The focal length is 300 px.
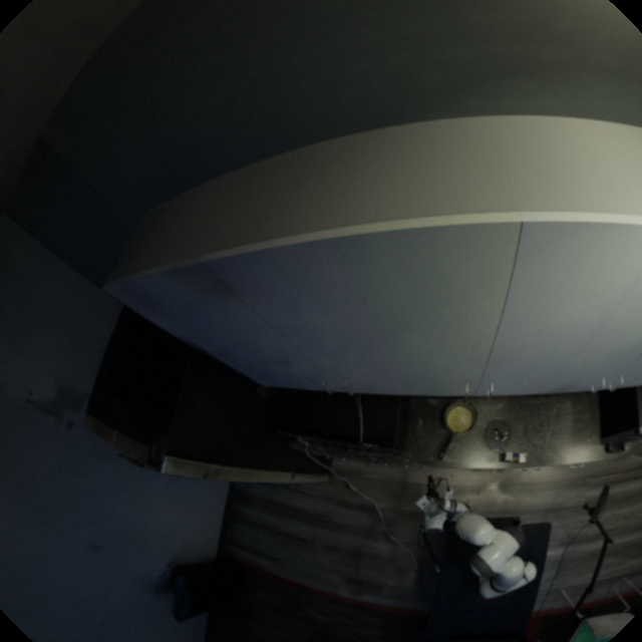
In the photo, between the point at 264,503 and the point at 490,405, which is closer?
the point at 490,405

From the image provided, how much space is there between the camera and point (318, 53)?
393 millimetres

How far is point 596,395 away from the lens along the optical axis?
1.102m

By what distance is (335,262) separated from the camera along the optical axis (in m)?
0.462

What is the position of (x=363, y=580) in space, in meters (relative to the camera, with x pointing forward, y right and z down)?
(1.762, 0.349, 2.121)

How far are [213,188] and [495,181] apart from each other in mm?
646

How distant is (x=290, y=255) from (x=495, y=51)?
0.541m

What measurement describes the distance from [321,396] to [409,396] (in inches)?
19.17

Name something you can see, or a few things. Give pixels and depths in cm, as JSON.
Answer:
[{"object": "silver pot", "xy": [467, 406], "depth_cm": 139.5}, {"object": "cupboard door", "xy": [178, 290], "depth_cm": 64.5}, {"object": "glass lid", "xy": [498, 433], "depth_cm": 126.2}]

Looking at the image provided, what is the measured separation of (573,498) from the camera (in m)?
1.420

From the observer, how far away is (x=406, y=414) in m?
1.442

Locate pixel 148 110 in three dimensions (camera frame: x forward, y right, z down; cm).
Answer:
(51.4, -42.2, -51.5)

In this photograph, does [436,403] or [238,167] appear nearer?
[238,167]

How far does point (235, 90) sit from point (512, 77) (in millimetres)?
556

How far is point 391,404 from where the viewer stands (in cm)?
126.4

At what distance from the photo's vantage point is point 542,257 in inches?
13.54

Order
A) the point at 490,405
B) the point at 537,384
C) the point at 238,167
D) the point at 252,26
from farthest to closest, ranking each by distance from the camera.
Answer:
1. the point at 490,405
2. the point at 537,384
3. the point at 238,167
4. the point at 252,26

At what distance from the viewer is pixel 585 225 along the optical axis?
0.875 feet
